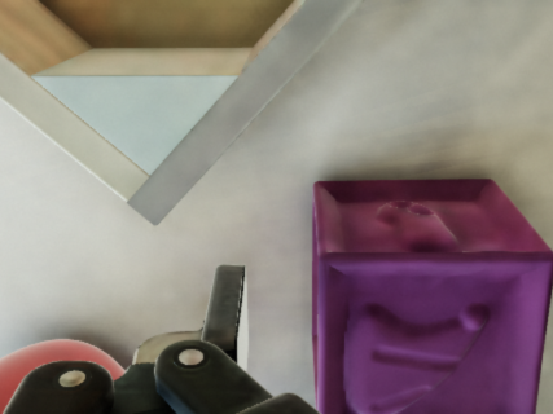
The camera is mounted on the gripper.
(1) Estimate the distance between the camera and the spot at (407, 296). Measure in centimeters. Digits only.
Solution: 16.4
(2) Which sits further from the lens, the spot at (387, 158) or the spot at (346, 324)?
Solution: spot at (387, 158)
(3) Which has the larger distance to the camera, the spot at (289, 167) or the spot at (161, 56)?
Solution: spot at (289, 167)
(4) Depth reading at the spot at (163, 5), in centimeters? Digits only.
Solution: 18.6
